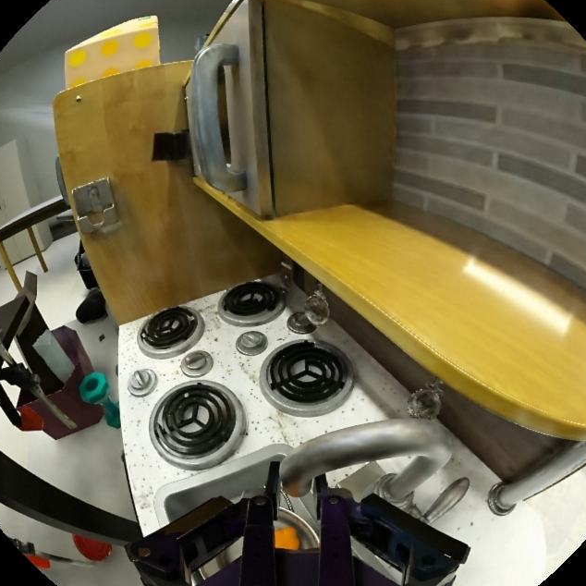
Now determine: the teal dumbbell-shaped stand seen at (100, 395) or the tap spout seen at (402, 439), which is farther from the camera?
teal dumbbell-shaped stand

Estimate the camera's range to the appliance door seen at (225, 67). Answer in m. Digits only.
0.146

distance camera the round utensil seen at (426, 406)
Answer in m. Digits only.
0.227

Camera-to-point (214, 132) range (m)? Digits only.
0.148

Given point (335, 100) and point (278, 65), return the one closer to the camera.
point (278, 65)

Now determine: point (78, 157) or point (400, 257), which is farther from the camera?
point (78, 157)

